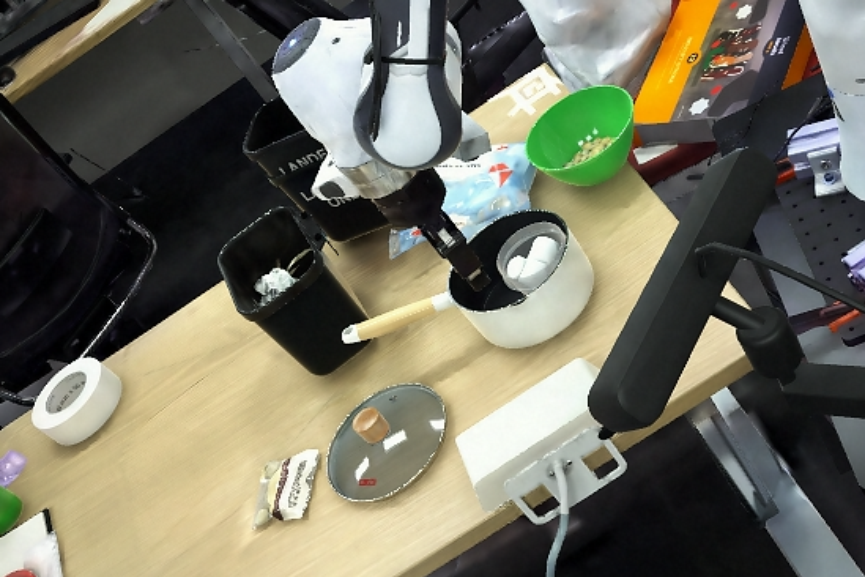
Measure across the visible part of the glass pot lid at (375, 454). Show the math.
Physical size ≈ 17.0 cm
Edges: (337, 494), (437, 393)
Size in pixels = √((437 - 337)² + (494 - 393)²) = 142 px
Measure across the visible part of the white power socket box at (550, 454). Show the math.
Physical size ≈ 13.5 cm
Edges: (514, 398), (580, 501)
Size in pixels = √((580 - 514)² + (501 - 398)²) = 122 px
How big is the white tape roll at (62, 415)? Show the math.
Physical size ≈ 13.0 cm
Edges: (45, 433), (108, 370)
Size in pixels = √((108 - 45)² + (433 - 370)²) = 89 px
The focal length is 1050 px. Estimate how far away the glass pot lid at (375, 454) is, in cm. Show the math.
Depth = focal length × physical size / size in pixels = 1050 × 17.0 / 142 = 125.7 cm
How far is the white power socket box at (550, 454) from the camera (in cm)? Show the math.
Depth = focal length × physical size / size in pixels = 1050 × 13.5 / 122 = 116.2 cm
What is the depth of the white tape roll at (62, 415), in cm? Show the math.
Depth = focal length × physical size / size in pixels = 1050 × 13.0 / 89 = 153.4 cm
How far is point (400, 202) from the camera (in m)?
1.106
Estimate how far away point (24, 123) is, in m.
2.460
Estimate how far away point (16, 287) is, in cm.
248.7
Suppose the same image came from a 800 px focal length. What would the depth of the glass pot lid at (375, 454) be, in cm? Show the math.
Depth = focal length × physical size / size in pixels = 800 × 17.0 / 142 = 95.8 cm
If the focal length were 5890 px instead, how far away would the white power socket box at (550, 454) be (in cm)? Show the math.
Depth = focal length × physical size / size in pixels = 5890 × 13.5 / 122 = 651.8 cm
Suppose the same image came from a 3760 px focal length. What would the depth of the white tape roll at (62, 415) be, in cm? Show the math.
Depth = focal length × physical size / size in pixels = 3760 × 13.0 / 89 = 549.2 cm
